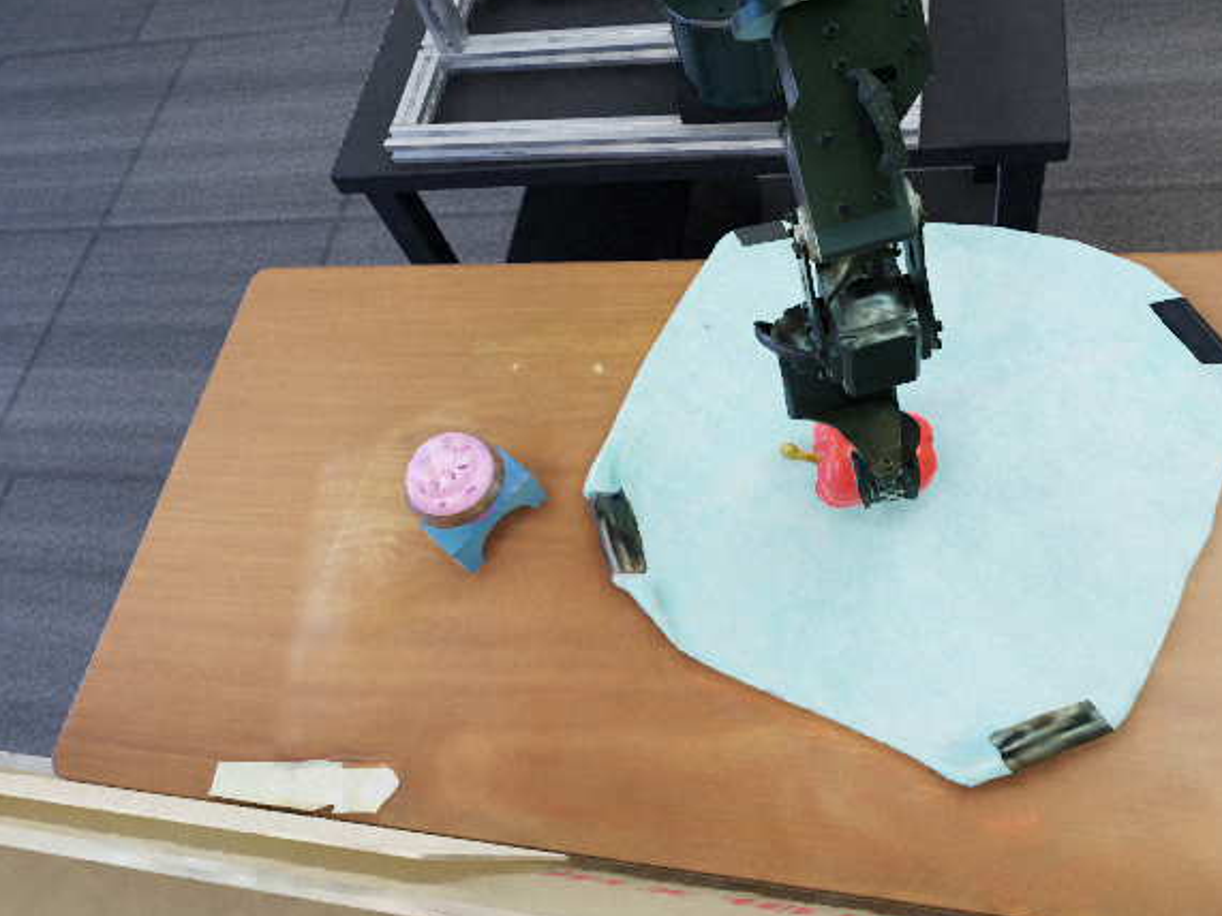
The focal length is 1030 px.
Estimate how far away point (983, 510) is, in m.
0.510
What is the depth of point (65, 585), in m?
1.509
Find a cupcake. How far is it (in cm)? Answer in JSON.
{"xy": [444, 486], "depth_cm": 50.5}
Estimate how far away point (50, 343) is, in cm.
177.5
